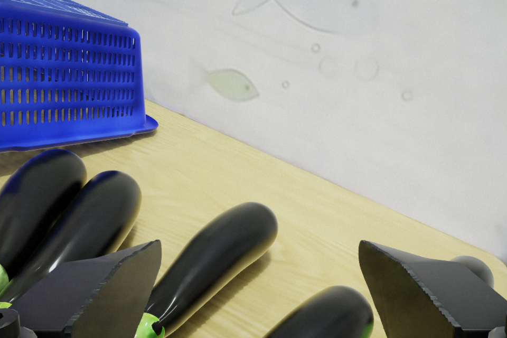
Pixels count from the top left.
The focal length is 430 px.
With respect to the gripper tips, the lateral displacement of the blue plastic basket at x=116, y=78 is 5.6 in left.
With respect to the gripper tips, the lateral displacement of pixel x=139, y=168 is 4.4 in left.
With respect to the gripper tips, the lateral displacement of pixel x=84, y=196 is 4.2 in left.
